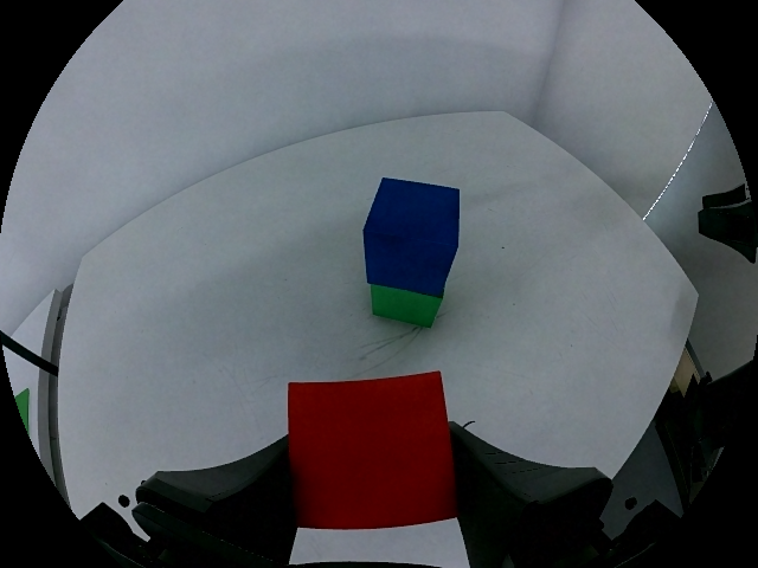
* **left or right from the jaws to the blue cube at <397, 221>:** right
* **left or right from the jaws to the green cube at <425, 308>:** right
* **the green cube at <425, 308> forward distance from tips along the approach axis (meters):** 0.09
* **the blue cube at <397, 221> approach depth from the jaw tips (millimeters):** 43
